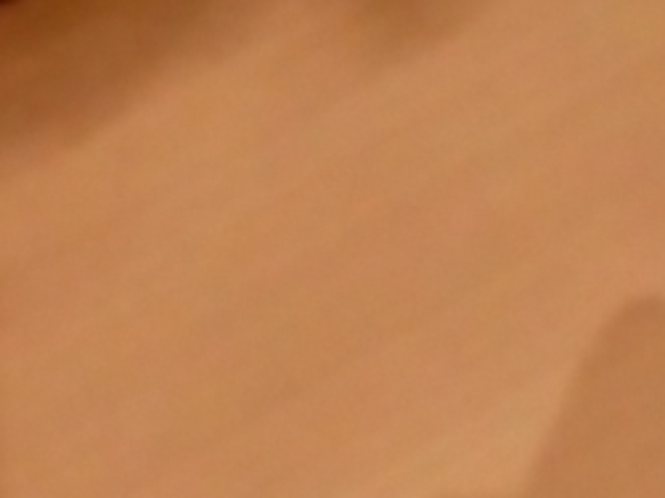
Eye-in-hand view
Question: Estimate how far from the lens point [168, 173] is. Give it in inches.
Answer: Looks like 7.4in.

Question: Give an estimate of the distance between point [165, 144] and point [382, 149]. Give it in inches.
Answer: I'd say 0.8in.

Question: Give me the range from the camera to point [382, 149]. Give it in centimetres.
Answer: The depth is 18.8cm.

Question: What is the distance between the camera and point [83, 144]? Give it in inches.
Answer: Its depth is about 7.4in.

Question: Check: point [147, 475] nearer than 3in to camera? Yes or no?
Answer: no

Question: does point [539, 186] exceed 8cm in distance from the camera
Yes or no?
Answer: yes

